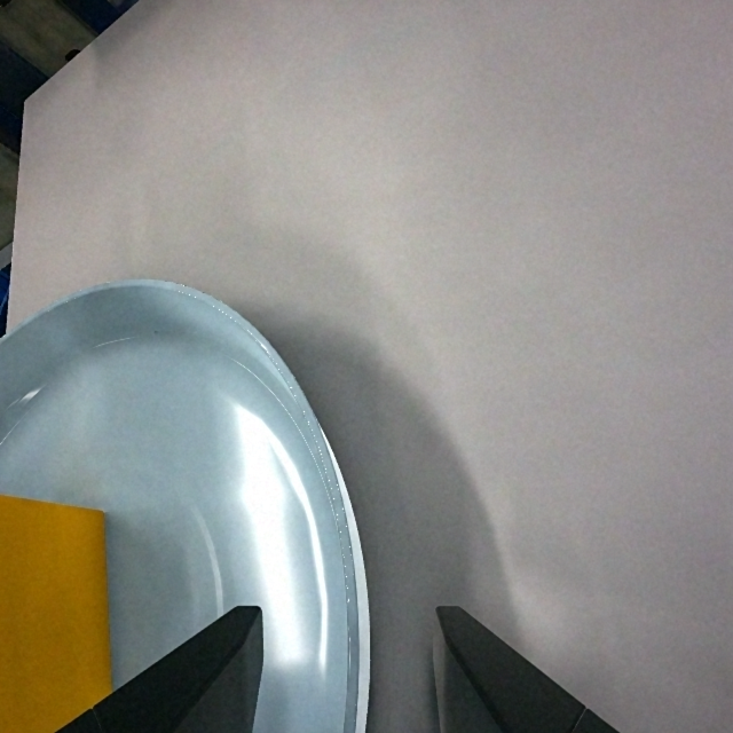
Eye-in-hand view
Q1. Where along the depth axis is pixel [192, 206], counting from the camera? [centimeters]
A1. approximately 20.8 centimeters

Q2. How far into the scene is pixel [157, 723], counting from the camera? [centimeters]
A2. approximately 6.4 centimeters

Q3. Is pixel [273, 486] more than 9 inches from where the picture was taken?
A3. no

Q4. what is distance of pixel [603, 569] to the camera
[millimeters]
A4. approximately 109 millimeters

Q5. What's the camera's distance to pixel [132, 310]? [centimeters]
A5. approximately 17.5 centimeters

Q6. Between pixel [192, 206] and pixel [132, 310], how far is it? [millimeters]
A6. approximately 50 millimeters

